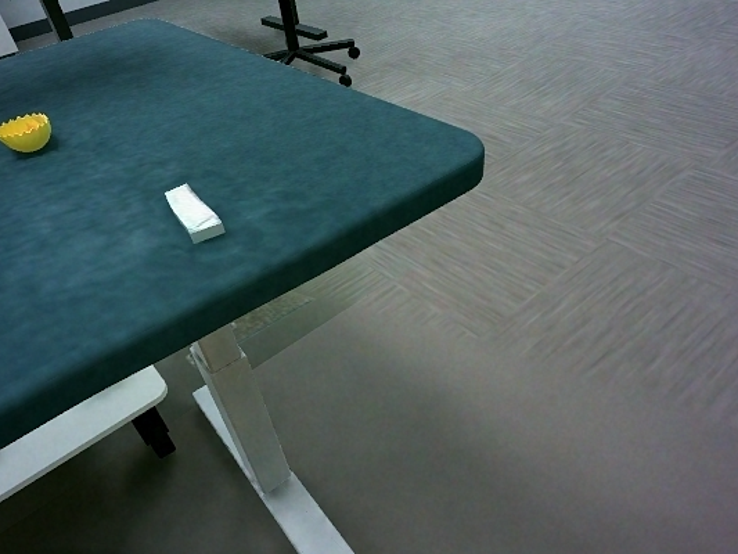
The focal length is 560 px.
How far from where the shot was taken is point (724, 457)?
1003mm

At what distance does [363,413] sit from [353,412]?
0.02m

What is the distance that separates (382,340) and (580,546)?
0.58 metres

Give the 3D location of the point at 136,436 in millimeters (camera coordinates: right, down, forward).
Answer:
(-492, 338, 1183)

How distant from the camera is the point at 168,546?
3.259ft

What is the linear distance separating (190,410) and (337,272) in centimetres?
52.7

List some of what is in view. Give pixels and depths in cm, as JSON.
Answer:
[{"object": "small white block", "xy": [197, 213], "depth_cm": 40.2}, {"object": "small yellow bowl", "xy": [27, 139], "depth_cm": 51.5}]

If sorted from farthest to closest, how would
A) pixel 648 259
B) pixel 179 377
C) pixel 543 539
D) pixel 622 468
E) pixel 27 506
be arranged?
pixel 648 259 → pixel 179 377 → pixel 27 506 → pixel 622 468 → pixel 543 539

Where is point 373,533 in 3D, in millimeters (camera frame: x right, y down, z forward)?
(7, 443, 969)

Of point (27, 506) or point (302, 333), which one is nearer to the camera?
point (27, 506)

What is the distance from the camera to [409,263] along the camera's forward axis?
4.982ft

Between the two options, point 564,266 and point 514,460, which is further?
point 564,266

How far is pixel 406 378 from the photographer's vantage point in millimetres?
1220

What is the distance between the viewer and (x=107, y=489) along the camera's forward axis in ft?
3.59

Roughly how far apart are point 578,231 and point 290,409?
910 mm

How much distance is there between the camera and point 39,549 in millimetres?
1017

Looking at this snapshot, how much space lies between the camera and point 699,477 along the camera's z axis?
0.98 metres

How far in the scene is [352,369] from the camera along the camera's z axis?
125.8 cm
